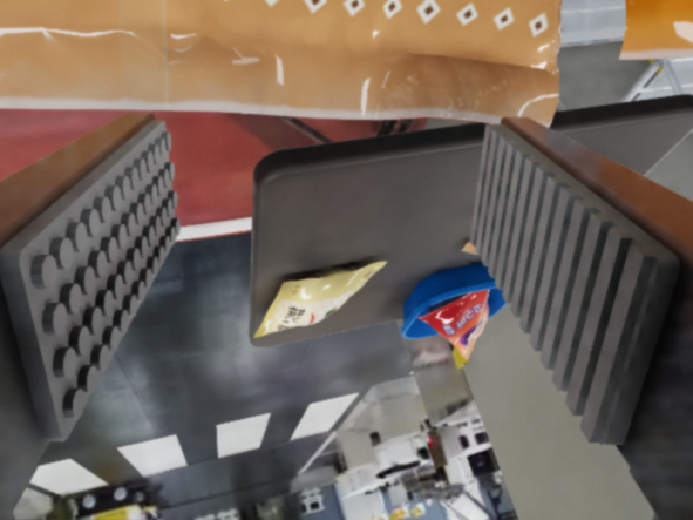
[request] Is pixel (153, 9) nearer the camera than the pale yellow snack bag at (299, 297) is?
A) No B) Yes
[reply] B
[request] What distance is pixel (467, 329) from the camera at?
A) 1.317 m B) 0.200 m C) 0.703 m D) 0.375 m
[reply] A
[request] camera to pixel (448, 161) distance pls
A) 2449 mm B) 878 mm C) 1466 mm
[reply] B
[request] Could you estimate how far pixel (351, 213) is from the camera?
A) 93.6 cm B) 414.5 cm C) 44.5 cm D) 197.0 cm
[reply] A
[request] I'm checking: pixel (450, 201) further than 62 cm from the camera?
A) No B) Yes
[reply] B
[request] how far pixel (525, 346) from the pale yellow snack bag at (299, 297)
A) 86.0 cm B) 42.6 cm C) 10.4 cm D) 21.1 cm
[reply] A
